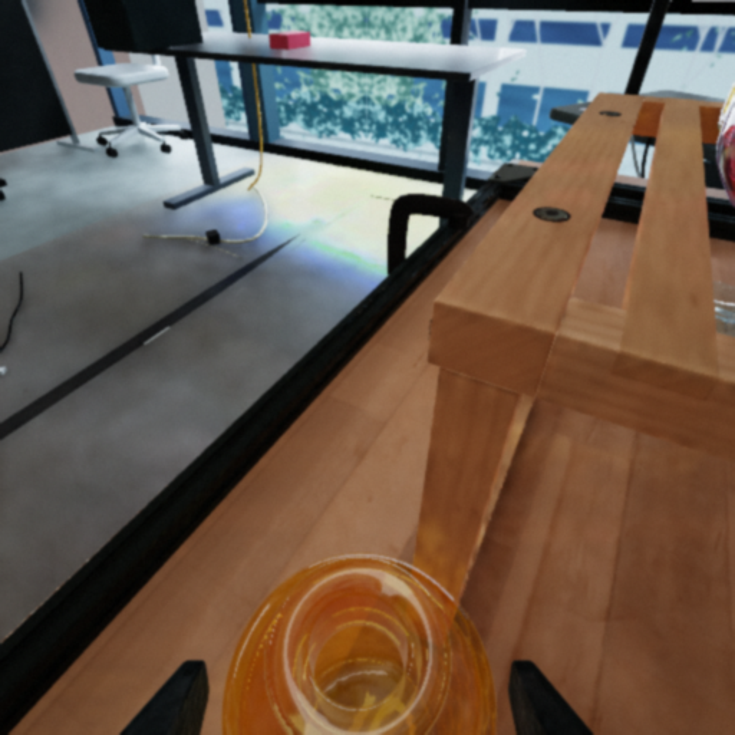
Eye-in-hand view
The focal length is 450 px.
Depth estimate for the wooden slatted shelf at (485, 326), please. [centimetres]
Around 8.9 cm.

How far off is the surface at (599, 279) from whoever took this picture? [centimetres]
Around 43.0 cm.

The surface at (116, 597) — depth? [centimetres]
Around 20.3 cm.

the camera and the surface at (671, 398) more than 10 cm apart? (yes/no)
No.

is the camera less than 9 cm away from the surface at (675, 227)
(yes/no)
No.

